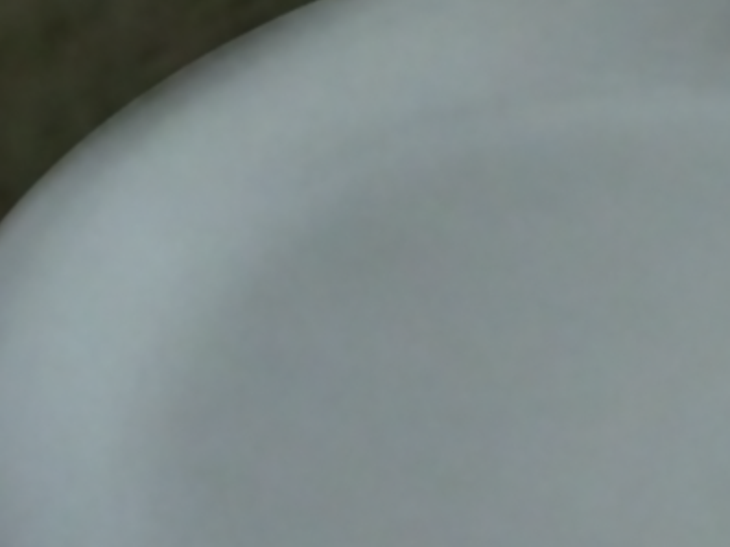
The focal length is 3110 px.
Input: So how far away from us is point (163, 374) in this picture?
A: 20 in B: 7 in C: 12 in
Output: A
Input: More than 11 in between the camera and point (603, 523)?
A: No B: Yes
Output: B
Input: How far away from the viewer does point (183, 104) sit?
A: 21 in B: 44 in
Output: A
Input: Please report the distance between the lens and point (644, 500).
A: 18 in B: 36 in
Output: A
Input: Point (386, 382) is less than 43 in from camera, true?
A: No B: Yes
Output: B
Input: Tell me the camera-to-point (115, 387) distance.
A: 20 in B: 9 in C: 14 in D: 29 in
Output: A
